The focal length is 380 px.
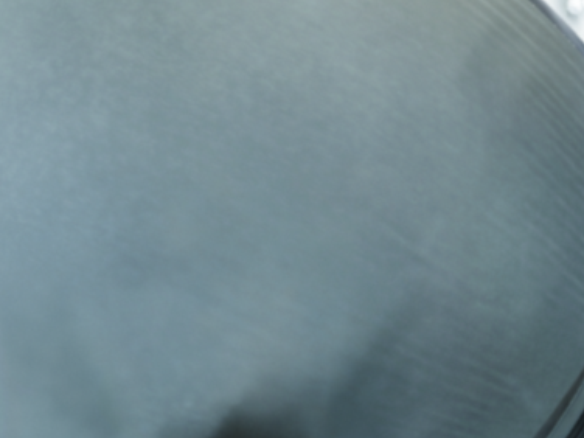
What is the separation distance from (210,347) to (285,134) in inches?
2.51

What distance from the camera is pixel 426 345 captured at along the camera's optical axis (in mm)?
116

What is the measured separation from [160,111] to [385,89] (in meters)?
0.064

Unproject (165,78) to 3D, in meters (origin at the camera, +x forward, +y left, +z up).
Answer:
(0.096, 0.033, 0.039)

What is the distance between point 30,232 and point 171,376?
0.061 metres

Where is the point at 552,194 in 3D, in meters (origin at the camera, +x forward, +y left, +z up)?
(0.119, -0.096, 0.012)

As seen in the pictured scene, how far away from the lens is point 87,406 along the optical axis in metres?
0.100

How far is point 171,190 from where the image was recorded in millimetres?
99

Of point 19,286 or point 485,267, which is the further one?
point 485,267

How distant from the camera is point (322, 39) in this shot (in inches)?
4.03

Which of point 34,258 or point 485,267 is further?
point 485,267

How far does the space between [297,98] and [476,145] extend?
2.30 inches

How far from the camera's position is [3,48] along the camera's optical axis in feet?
0.284

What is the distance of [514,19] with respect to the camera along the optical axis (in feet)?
0.367

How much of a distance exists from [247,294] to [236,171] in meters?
0.034

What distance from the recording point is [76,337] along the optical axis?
0.098 m

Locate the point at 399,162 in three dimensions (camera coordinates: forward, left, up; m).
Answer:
(0.109, -0.032, 0.017)

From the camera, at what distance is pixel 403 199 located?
11.0 centimetres

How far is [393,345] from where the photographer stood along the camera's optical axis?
114 millimetres
